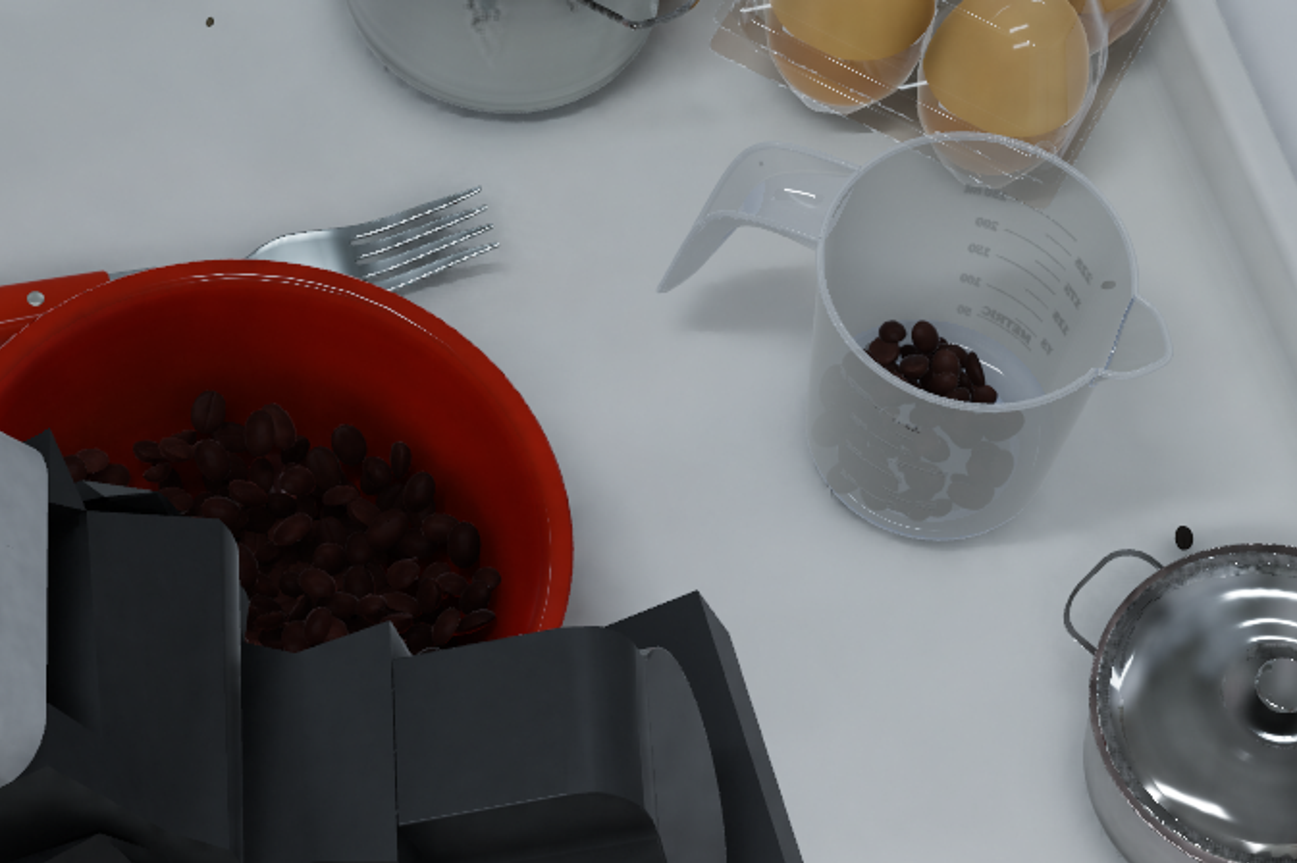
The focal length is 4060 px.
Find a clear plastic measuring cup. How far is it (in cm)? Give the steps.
Pixel: (1020, 305)
Opposite edges: (766, 140), (1066, 440)
Apparent size = sqrt((1066 - 766)**2 + (440 - 140)**2) = 424 px
Actual size ~ 10.9 cm
Distance = focal length * actual size / apparent size = 4060 * 10.9 / 424 = 104.4 cm
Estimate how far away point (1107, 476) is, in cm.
111.1
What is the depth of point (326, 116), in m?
1.128
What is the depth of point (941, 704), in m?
1.077
